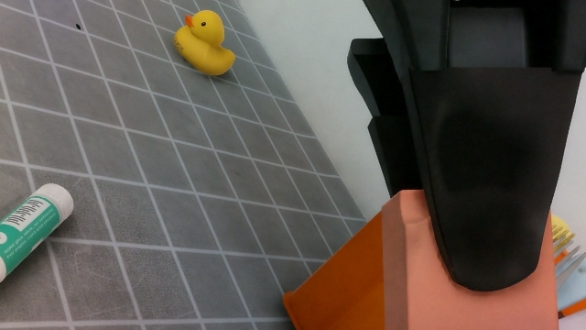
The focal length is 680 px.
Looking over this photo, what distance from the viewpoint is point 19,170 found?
0.348m

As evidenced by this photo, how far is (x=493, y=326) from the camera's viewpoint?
15.3 cm

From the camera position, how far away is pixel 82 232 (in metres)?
0.348

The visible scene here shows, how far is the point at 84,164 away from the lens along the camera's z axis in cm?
38.6

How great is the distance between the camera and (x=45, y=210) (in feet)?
1.028

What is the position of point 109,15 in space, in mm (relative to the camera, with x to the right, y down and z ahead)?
(-143, -117, 528)

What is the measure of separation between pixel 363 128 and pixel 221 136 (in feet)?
0.490

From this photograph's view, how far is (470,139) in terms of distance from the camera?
15.1cm

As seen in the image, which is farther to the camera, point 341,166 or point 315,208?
point 341,166

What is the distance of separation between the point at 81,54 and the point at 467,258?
14.72 inches

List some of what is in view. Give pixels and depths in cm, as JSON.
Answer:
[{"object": "grey fork", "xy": [561, 279], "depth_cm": 35.2}, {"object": "yellow rubber duck", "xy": [211, 58], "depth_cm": 55.9}]

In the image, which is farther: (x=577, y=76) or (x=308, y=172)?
(x=308, y=172)

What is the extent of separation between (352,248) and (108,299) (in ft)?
0.455

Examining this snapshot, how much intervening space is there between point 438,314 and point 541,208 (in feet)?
0.109

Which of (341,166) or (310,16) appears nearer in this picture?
(341,166)

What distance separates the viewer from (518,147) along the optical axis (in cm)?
15.1

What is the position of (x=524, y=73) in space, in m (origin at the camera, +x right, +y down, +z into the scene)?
(0.051, -0.020, 0.151)

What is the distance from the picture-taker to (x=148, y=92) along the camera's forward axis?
488 mm
